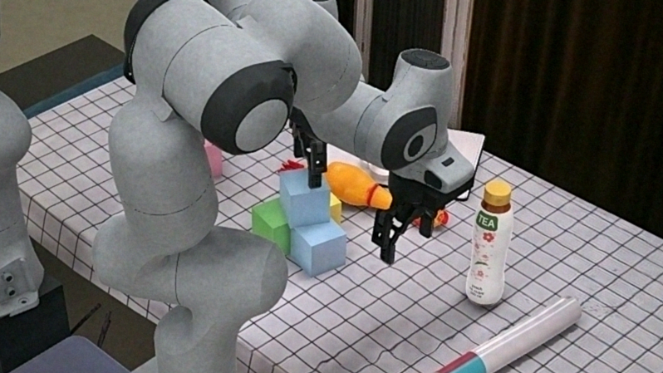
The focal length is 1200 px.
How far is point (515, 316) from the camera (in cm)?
201.3
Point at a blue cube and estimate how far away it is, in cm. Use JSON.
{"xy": [307, 246], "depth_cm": 202.8}
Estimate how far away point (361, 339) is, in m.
1.956
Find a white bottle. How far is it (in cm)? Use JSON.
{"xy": [482, 288], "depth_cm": 199.6}
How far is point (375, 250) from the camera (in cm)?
212.5
